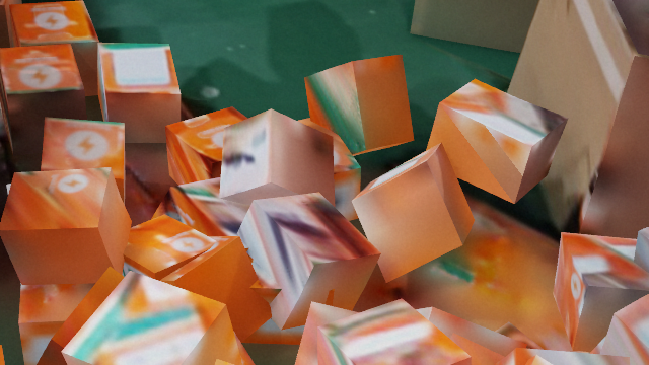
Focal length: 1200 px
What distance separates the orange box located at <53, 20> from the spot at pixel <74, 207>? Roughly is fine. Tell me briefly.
My estimate is 21 centimeters.

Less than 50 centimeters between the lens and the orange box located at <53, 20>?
No.

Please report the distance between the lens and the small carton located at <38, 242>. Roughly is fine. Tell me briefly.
57 centimeters or so.

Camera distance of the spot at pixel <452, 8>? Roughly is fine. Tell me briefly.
About 83 centimeters.

